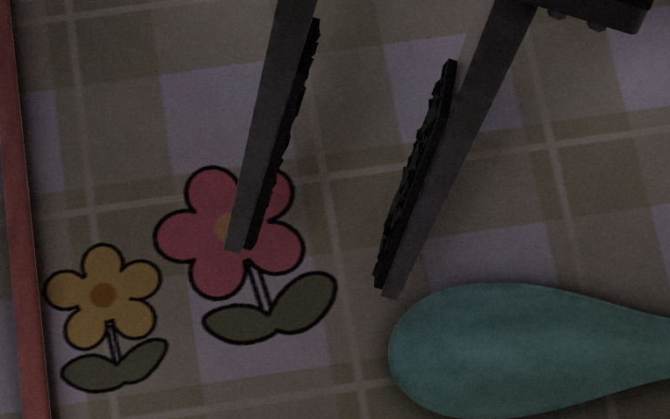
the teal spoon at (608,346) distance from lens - 434 mm
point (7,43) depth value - 476 mm
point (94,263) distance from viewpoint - 459 mm
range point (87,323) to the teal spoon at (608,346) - 139 mm
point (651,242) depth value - 465 mm
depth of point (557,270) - 461 mm
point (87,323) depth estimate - 453 mm
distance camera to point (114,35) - 485 mm
